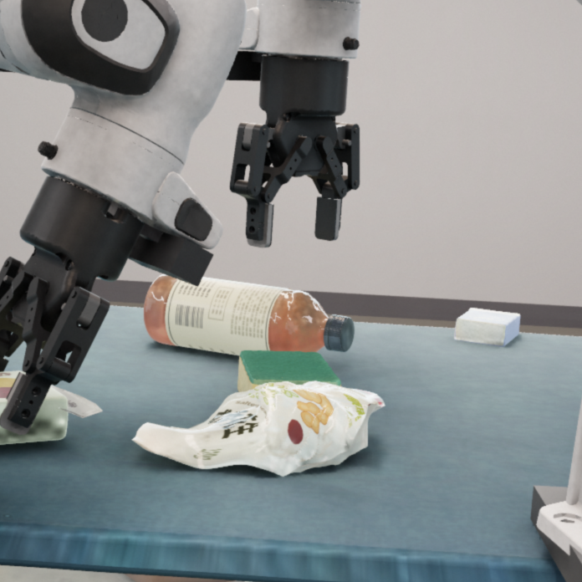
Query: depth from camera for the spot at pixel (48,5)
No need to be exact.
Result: 36 inches.
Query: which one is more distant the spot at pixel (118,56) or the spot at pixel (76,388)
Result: The spot at pixel (76,388).
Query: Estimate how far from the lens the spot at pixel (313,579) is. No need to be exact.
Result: 33 inches.
